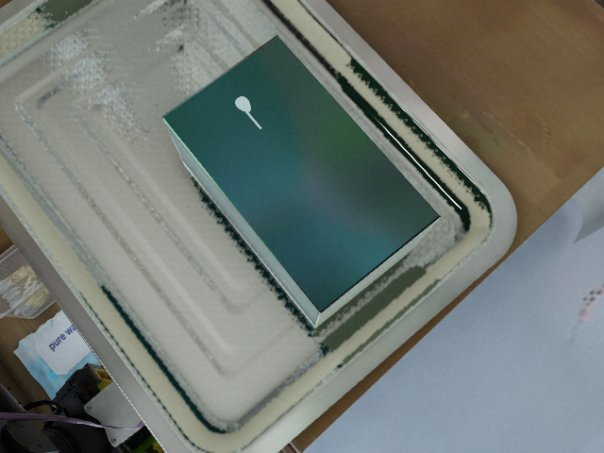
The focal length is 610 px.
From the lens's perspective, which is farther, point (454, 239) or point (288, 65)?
point (454, 239)

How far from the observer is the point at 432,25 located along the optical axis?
0.455 meters

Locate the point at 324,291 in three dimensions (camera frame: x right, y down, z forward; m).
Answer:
(0.012, 0.034, 0.322)

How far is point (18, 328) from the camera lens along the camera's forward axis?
77.8 cm

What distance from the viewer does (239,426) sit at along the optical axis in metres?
0.374

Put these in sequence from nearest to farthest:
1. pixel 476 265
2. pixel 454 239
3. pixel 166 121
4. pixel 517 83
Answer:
pixel 166 121, pixel 476 265, pixel 454 239, pixel 517 83

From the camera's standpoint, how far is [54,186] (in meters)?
0.416

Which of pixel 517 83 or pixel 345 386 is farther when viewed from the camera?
pixel 517 83

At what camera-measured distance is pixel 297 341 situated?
0.391 m

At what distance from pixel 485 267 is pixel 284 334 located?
133 mm

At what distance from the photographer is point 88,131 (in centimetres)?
42.7

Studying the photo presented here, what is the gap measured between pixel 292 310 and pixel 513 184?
17.5cm

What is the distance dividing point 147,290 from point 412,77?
0.239 m

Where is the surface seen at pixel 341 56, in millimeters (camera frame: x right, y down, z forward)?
(27, -118, 426)

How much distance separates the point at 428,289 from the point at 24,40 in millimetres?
332

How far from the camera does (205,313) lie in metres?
0.395

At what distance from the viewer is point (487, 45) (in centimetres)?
45.1
